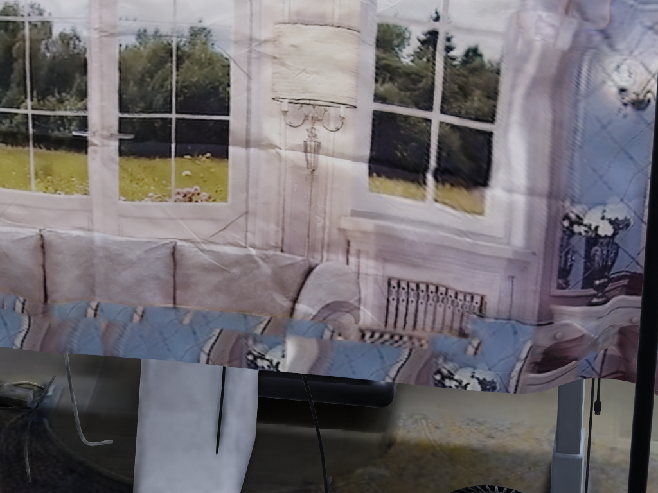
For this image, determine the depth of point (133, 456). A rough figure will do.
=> It's 3.9 metres away.
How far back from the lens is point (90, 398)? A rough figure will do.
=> Estimated at 4.1 metres.
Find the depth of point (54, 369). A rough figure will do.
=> It's 4.2 metres away.
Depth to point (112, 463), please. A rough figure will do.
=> 3.9 metres or so.
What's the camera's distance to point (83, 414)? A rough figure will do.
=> The depth is 4.0 metres.
